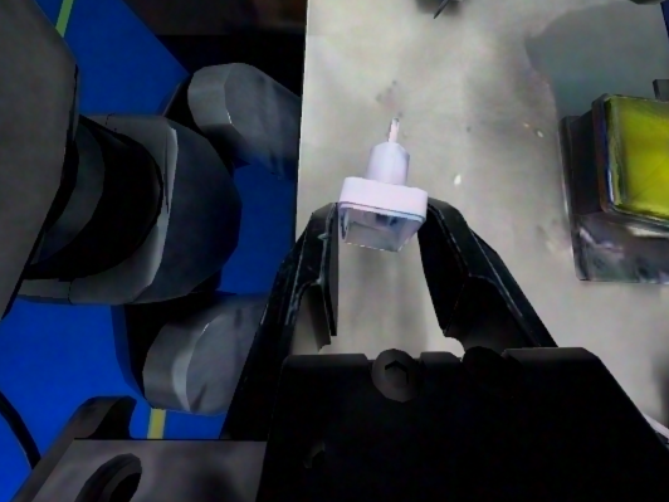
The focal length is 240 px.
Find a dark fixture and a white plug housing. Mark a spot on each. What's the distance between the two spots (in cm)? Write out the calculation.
Dark fixture: at (628, 238), depth ≈ 14.0 cm
White plug housing: at (396, 215), depth ≈ 7.3 cm
Gap in the image plane ≈ 14.5 cm
Depth gap = 14.0 - 7.3 = 6.7 cm
Total distance = sqrt(gap in the image plane^2 + depth gap^2) = sqrt(14.5^2 + 6.7^2) = 16.0 cm
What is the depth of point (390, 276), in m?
0.146
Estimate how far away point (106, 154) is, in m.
0.130
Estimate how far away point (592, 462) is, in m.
0.020
